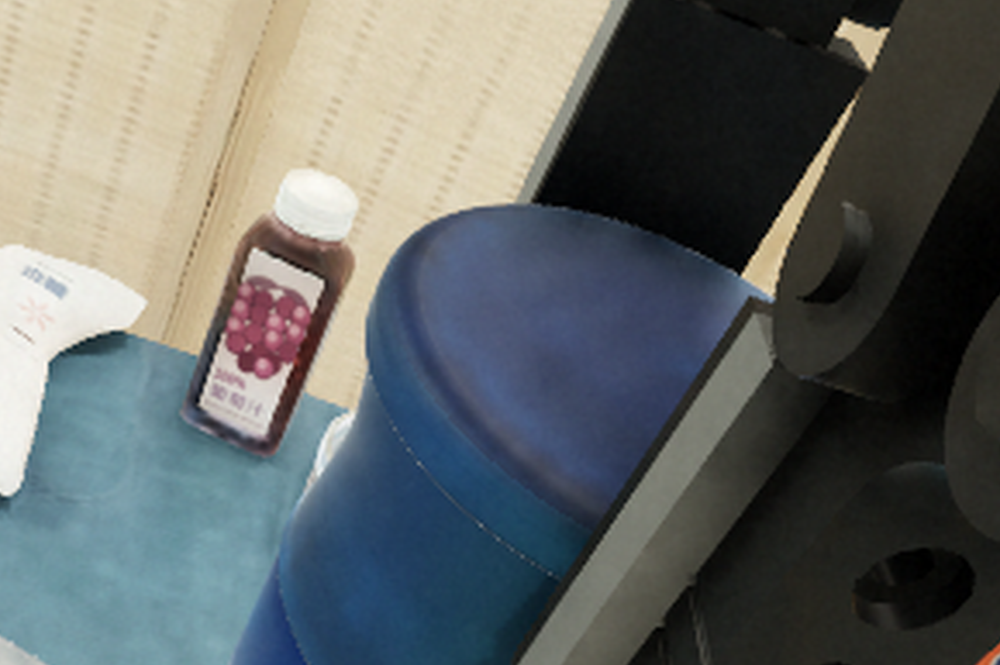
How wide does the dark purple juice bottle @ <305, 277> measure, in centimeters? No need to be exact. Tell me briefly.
Something like 6 centimeters.
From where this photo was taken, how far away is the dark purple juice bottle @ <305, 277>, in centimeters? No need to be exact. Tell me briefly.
Roughly 68 centimeters.
